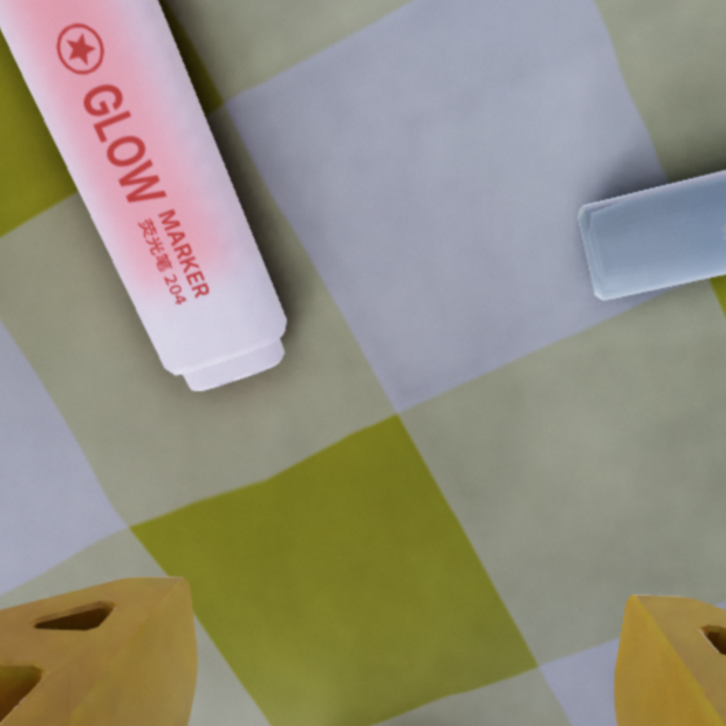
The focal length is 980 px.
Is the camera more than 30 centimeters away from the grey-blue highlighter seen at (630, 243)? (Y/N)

N

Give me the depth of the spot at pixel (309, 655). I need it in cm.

18.6 centimeters

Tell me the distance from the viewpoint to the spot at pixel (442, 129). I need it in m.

0.151 meters

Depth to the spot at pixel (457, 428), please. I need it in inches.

6.5 inches

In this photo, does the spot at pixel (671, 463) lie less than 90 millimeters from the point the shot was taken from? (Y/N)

N

